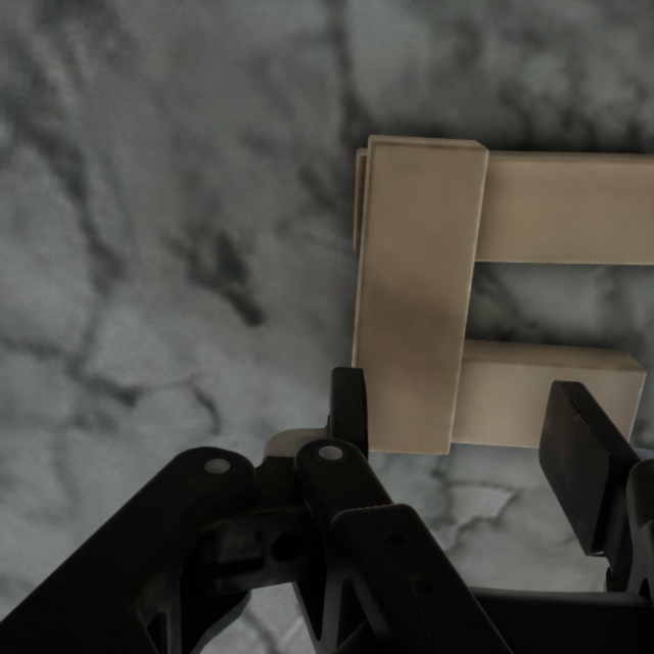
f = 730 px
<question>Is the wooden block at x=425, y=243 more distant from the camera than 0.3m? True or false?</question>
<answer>False.</answer>
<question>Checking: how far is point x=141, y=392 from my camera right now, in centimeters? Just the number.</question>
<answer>20.9</answer>
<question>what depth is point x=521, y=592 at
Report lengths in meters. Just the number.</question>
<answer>0.098</answer>
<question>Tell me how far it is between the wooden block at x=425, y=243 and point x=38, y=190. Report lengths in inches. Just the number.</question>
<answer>4.0</answer>
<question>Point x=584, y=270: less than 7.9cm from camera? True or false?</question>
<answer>False.</answer>
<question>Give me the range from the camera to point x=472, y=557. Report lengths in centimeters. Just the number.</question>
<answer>23.0</answer>
